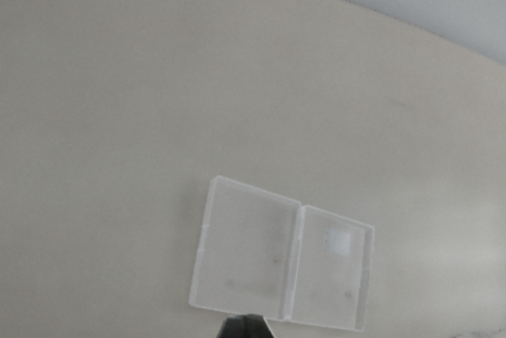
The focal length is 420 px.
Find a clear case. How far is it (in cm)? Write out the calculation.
Pixel: (333, 254)
Opposite edges: (275, 320), (296, 200)
Apparent size = √((296 - 275)² + (320 - 200)²) = 122 px
Real size ≈ 11.1 cm
Depth = focal length × real size / apparent size = 420 × 11.1 / 122 = 38.2 cm
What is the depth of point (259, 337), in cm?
9.8
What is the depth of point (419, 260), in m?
0.467
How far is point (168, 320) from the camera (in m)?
0.319
